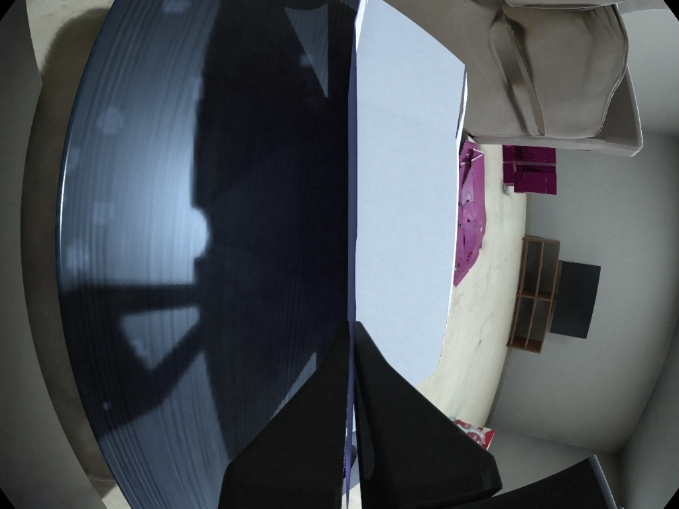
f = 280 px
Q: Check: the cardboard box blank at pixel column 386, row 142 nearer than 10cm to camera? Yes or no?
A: no
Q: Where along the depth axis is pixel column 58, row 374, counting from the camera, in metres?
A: 0.177m
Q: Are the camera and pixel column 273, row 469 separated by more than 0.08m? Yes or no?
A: no
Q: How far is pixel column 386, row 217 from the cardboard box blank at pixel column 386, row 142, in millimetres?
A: 48mm
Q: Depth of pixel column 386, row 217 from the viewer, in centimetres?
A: 17.7cm
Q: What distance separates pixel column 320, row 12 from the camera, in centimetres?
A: 12.7cm
